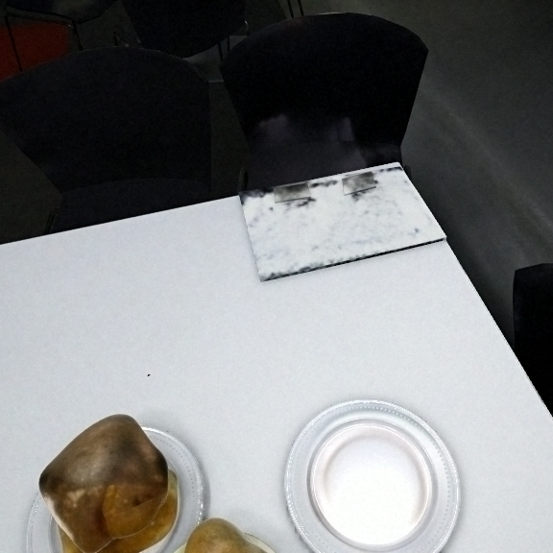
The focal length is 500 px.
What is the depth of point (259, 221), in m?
0.82
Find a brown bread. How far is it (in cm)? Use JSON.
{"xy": [82, 483], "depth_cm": 46.8}
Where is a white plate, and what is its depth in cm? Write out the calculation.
Position in the image: (369, 482)
Endpoints: (284, 475), (458, 475)
Apparent size = 458 - 284 = 174 px
Real size ~ 19.1 cm
Distance = focal length * real size / apparent size = 500 * 19.1 / 174 = 54.9 cm
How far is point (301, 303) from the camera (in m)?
0.72
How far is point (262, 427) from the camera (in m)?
0.60
